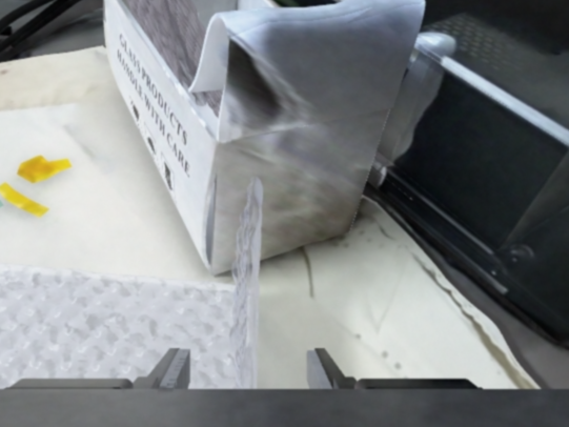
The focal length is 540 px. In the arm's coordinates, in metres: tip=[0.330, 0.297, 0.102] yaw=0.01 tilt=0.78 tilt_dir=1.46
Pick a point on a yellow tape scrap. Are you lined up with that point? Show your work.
Yellow tape scrap: pixel (32, 168)
Where the gripper would land if lowered straight down: (240, 396)
Gap right in the image ≈ -0.127 m
Gap up in the image ≈ 0.156 m
Image right, in the arm's axes = (cos(yaw), sin(yaw)) = (cos(0.01), sin(0.01)) = (1.000, 0.010)
Image up, in the arm's axes = (-sin(yaw), cos(yaw)) = (-0.010, 1.000)
Move = gap right × image right + gap up × image up = -0.127 × (1.000, 0.010) + 0.156 × (-0.010, 1.000) = (-0.129, 0.155) m
New position = tip + move = (0.330, 0.297) + (-0.129, 0.155) = (0.201, 0.452) m
Distance to move = √((-0.129)² + 0.155²) = 0.202 m
Lined up (within 0.02 m)? 0.202 ≥ 0.02, so no
